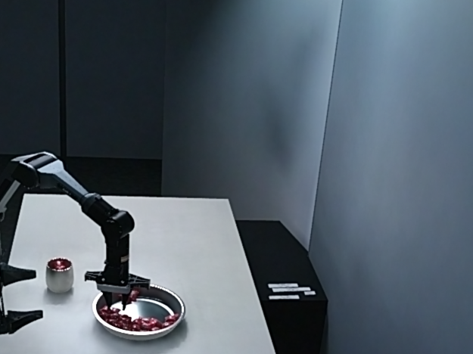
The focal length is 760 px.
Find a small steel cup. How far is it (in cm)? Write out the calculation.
Position in the image: (57, 280)
Edge pixels: (59, 257), (59, 292)
Size in the image = 292 - 257 = 35 px
Physical size ≈ 9.5 cm
Distance from the camera = focal length × physical size / size in the image = 760 × 9.5 / 35 = 206.3 cm
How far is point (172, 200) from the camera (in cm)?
252.7
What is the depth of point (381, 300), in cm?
191.6
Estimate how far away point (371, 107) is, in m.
1.98
